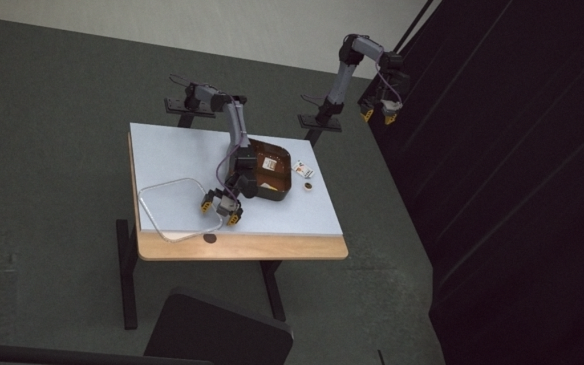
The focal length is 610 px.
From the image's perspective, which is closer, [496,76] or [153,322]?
[153,322]

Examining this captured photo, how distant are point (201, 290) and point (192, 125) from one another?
3.464 feet

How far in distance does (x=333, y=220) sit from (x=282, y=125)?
1.35 m

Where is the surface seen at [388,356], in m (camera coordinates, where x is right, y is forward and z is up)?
(0.449, 2.831, -0.814)

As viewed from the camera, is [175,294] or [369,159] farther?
[369,159]

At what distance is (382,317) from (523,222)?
2.686 feet

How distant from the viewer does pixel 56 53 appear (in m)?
3.33

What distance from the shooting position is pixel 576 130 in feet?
8.17

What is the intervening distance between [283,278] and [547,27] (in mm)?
1657

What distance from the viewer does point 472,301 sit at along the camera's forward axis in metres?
2.80

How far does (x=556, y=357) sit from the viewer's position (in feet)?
7.70

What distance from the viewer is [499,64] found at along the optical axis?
117.04 inches

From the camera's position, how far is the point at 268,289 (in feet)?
9.16

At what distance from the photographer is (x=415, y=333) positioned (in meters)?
2.99

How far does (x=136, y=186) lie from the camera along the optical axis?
85.67 inches

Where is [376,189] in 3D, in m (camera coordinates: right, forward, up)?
(0.500, 3.604, -0.039)

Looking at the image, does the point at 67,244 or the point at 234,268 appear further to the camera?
the point at 234,268
